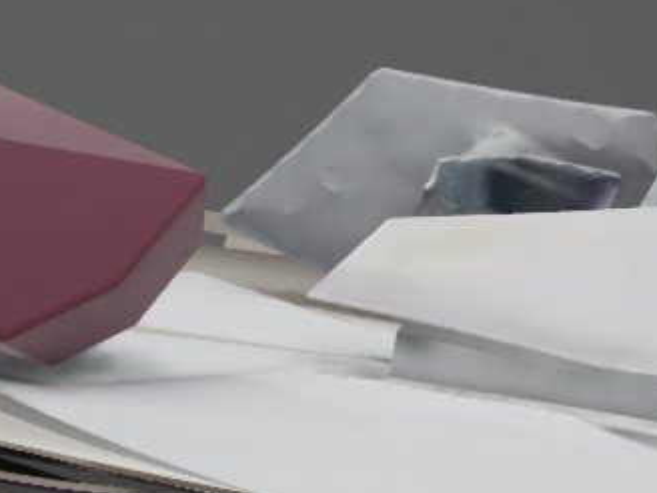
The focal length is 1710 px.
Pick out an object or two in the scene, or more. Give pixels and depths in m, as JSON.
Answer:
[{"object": "white rectangular block", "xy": [523, 321], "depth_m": 1.121}]

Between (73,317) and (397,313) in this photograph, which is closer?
(73,317)

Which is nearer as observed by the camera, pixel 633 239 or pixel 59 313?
pixel 59 313

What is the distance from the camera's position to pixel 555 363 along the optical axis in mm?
1129

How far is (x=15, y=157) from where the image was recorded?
838 millimetres

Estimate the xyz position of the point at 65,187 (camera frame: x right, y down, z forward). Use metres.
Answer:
(-0.130, -0.029, 0.837)

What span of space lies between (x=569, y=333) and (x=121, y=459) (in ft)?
1.933

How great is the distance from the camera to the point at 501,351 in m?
1.130

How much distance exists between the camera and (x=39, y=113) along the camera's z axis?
0.907 meters

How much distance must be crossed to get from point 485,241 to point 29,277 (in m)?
0.474

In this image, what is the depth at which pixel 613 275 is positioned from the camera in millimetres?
1156

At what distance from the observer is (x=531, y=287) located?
1.150 m

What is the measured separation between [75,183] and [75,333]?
0.245ft

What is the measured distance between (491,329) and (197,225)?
9.37 inches

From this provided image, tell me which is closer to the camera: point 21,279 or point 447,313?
point 21,279

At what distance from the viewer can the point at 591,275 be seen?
3.798ft

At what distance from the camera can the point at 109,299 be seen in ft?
2.723

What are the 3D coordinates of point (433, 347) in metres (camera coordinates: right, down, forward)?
(0.068, 0.066, 1.129)
